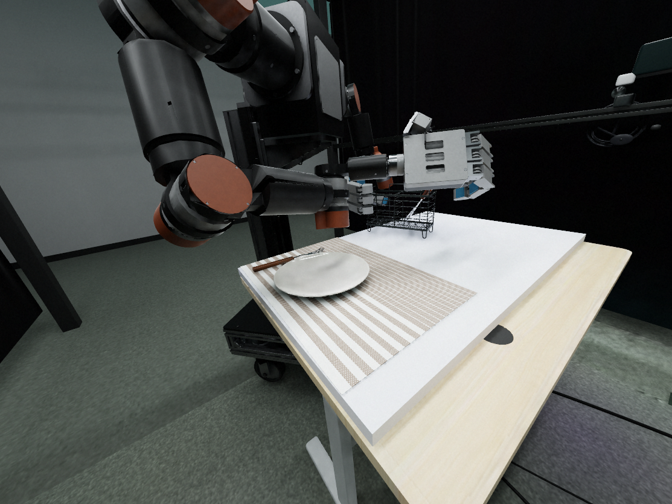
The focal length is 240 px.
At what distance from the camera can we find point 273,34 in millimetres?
477

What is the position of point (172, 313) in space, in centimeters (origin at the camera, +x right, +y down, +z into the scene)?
(-116.1, 44.7, 173.6)

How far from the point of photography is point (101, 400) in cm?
111.6

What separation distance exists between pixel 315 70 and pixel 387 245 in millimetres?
502

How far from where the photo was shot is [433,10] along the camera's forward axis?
144.8cm

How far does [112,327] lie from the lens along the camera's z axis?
1645mm

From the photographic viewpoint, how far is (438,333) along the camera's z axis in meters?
0.335

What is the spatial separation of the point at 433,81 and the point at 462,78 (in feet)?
0.735

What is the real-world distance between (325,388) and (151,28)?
544 mm

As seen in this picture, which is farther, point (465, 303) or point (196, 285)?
point (196, 285)

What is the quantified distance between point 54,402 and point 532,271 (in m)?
1.928

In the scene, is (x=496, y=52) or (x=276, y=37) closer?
(x=276, y=37)

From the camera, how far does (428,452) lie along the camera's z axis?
220 millimetres

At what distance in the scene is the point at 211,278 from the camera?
2222mm

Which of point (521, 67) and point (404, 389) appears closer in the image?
point (404, 389)

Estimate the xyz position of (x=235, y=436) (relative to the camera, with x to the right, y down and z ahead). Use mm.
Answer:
(-375, 701, 905)

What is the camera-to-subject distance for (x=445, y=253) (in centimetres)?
58.8
